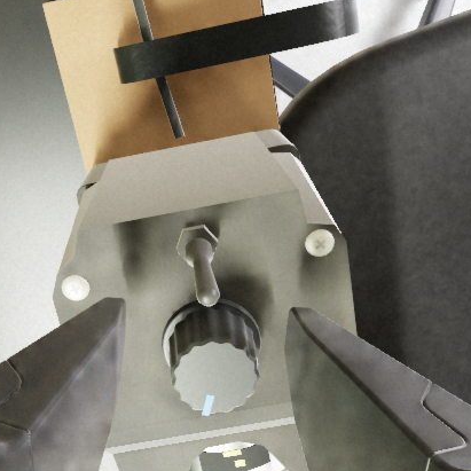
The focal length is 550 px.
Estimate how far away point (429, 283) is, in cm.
60.5
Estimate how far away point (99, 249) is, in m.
0.116
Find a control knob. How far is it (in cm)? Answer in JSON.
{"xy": [217, 371], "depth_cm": 10.9}
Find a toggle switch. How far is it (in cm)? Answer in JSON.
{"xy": [195, 250], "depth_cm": 10.9}
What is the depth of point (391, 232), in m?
0.587
